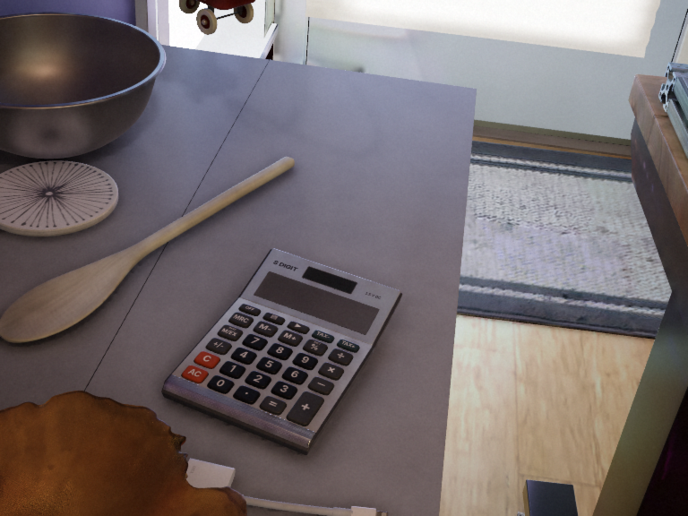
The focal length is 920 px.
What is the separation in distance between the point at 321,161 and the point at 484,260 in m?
1.26

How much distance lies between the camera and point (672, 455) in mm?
811

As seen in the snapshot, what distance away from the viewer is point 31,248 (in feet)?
2.21

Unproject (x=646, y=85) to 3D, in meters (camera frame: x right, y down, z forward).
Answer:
(0.314, -0.179, 0.951)

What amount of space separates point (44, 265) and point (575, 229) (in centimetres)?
168.3

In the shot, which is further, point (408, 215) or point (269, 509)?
point (408, 215)

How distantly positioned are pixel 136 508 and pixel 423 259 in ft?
1.06

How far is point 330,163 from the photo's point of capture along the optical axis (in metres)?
0.81

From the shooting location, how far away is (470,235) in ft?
6.89

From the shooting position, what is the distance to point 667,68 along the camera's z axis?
91.0 centimetres

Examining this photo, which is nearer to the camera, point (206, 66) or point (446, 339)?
point (446, 339)

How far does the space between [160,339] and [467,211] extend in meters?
1.64

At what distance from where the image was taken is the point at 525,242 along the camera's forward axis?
2.10 meters

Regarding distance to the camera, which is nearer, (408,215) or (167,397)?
(167,397)

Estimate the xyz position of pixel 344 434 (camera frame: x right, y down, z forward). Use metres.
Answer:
(0.000, 0.106, 0.547)

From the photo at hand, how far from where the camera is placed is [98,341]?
0.60 m

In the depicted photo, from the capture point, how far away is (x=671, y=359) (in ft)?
2.66
